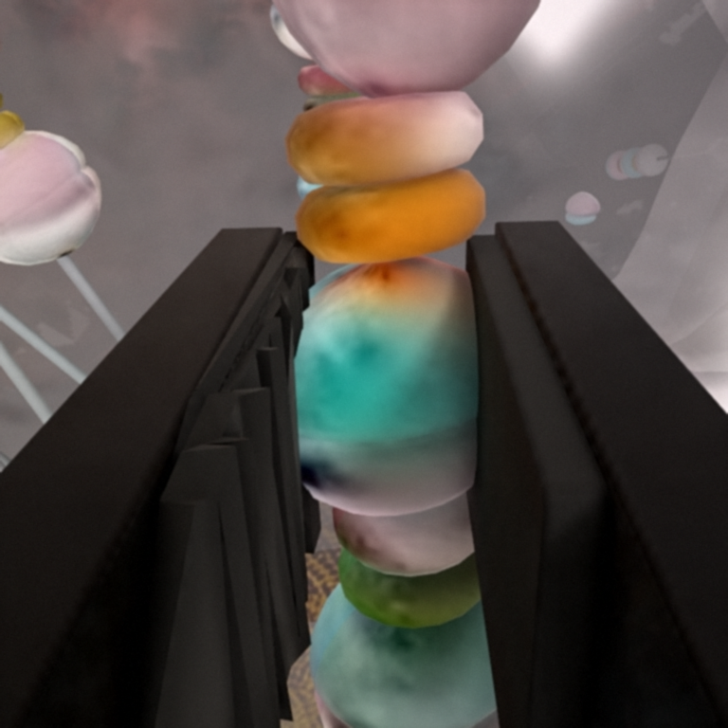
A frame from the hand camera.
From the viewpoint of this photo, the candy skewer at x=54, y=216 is 159 millimeters away.
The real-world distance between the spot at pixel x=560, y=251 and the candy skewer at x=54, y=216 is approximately 127 millimeters.
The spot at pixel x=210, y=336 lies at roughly 51 millimeters from the camera.
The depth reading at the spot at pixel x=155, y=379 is 46 millimeters.
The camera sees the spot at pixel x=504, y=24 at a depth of 60 millimeters.
